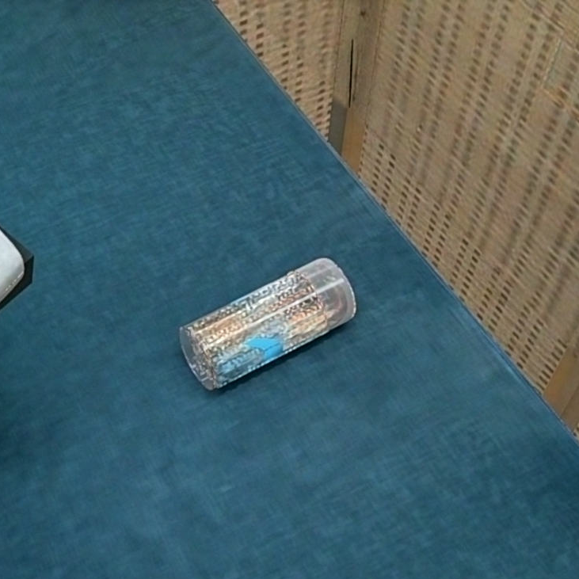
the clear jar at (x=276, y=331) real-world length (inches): 4.0
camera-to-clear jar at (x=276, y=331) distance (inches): 25.5
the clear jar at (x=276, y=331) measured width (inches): 1.9
